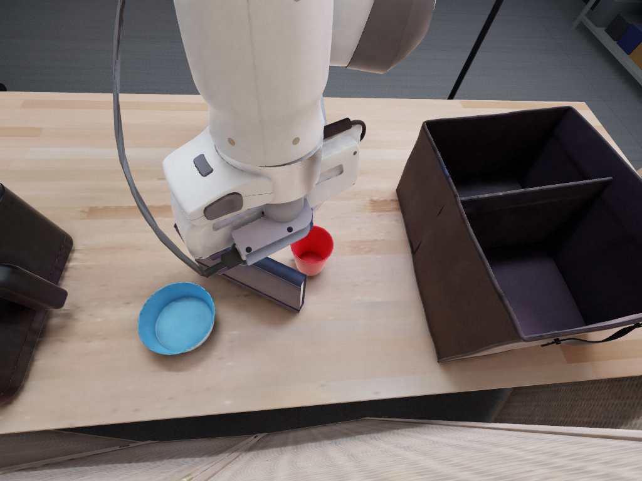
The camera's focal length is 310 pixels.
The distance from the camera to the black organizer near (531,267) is 25.5in.
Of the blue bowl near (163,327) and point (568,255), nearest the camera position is the blue bowl near (163,327).
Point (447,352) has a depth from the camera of 20.0in.
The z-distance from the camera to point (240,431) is 44.3in.
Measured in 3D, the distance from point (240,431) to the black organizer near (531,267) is 42.6in.
